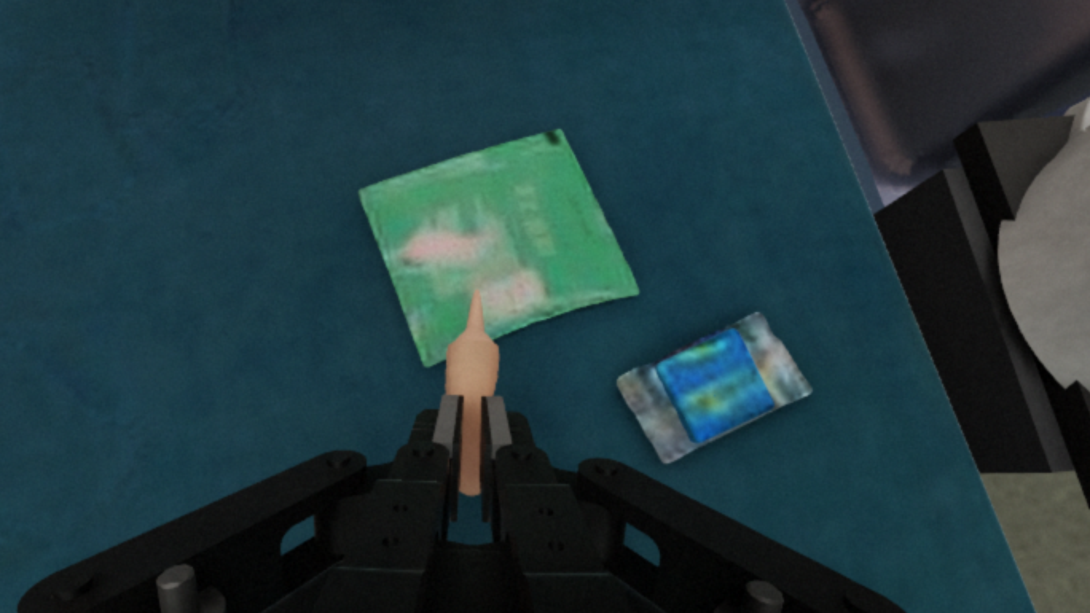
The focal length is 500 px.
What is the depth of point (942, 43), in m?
0.346
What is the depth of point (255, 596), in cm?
9.0
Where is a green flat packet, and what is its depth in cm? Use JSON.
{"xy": [446, 247], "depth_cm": 21.4}
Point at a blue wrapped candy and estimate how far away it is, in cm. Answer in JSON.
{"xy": [700, 381], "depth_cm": 19.6}
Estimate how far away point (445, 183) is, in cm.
22.3
